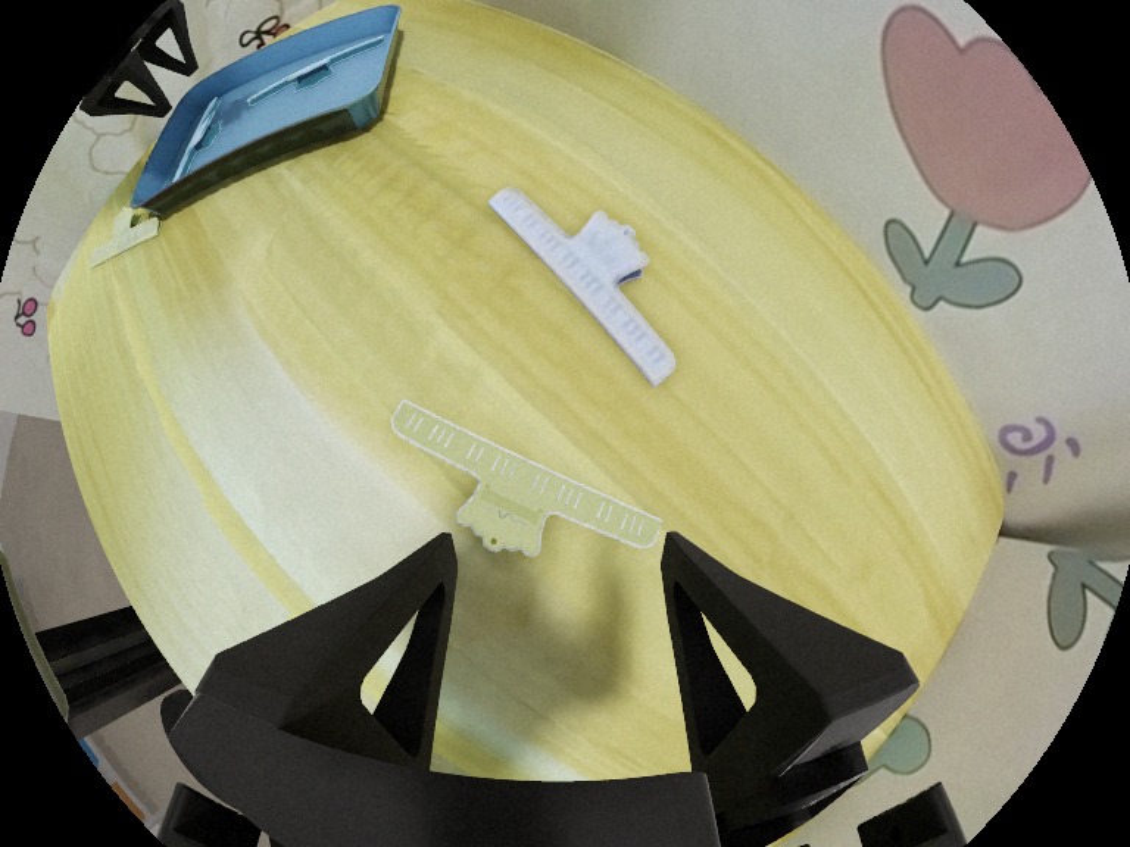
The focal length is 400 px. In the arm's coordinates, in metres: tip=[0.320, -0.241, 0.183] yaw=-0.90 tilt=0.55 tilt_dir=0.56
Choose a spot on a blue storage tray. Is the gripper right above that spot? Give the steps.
Blue storage tray: pixel (290, 111)
Going straight down, the gripper lands at: (548, 516)
Gap right in the picture ≈ -0.227 m
Gap up in the picture ≈ 0.318 m
Picture right, in the arm's axes = (cos(yaw), sin(yaw)) = (cos(-0.90), sin(-0.90)) = (0.622, -0.783)
Picture up, in the arm's axes = (-sin(yaw), cos(yaw)) = (0.783, 0.622)
Move = gap right × picture right + gap up × picture up = -0.227 × (0.622, -0.783) + 0.318 × (0.783, 0.622) = (0.108, 0.376) m
Goal = tip + move = (0.320, -0.241) + (0.108, 0.376) = (0.428, 0.135) m
Distance to move = √(0.108² + 0.376²) = 0.391 m
Lined up (within 0.02 m)? 0.391 ≥ 0.02, so no
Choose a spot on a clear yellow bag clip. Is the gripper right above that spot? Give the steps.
Clear yellow bag clip: pixel (511, 487)
Going straight down, the gripper lands at: (548, 516)
Gap right in the picture ≈ -0.018 m
Gap up in the picture ≈ 0.014 m
Picture right, in the arm's axes = (cos(yaw), sin(yaw)) = (cos(-0.90), sin(-0.90)) = (0.622, -0.783)
Picture up, in the arm's axes = (-sin(yaw), cos(yaw)) = (0.783, 0.622)
Move = gap right × picture right + gap up × picture up = -0.018 × (0.622, -0.783) + 0.014 × (0.783, 0.622) = (0.000, 0.023) m
Goal = tip + move = (0.320, -0.241) + (0.000, 0.023) = (0.320, -0.218) m
Distance to move = √(0.000² + 0.023²) = 0.023 m
Lined up (within 0.02 m)? 0.023 ≥ 0.02, so no
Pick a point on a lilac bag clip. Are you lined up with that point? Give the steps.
Lilac bag clip: pixel (590, 253)
Going straight down, the gripper lands at: (548, 516)
Gap right in the picture ≈ 0.022 m
Gap up in the picture ≈ 0.137 m
Picture right, in the arm's axes = (cos(yaw), sin(yaw)) = (cos(-0.90), sin(-0.90)) = (0.622, -0.783)
Picture up, in the arm's axes = (-sin(yaw), cos(yaw)) = (0.783, 0.622)
Move = gap right × picture right + gap up × picture up = 0.022 × (0.622, -0.783) + 0.137 × (0.783, 0.622) = (0.121, 0.068) m
Goal = tip + move = (0.320, -0.241) + (0.121, 0.068) = (0.441, -0.173) m
Distance to move = √(0.121² + 0.068²) = 0.139 m
Lined up (within 0.02 m)? 0.139 ≥ 0.02, so no
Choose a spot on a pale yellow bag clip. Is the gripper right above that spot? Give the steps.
Pale yellow bag clip: pixel (156, 225)
Going straight down, the gripper lands at: (548, 516)
Gap right in the picture ≈ -0.350 m
Gap up in the picture ≈ 0.220 m
Picture right, in the arm's axes = (cos(yaw), sin(yaw)) = (cos(-0.90), sin(-0.90)) = (0.622, -0.783)
Picture up, in the arm's axes = (-sin(yaw), cos(yaw)) = (0.783, 0.622)
Move = gap right × picture right + gap up × picture up = -0.350 × (0.622, -0.783) + 0.220 × (0.783, 0.622) = (-0.045, 0.411) m
Goal = tip + move = (0.320, -0.241) + (-0.045, 0.411) = (0.275, 0.170) m
Distance to move = √((-0.045)² + 0.411²) = 0.413 m
Lined up (within 0.02 m)? 0.413 ≥ 0.02, so no
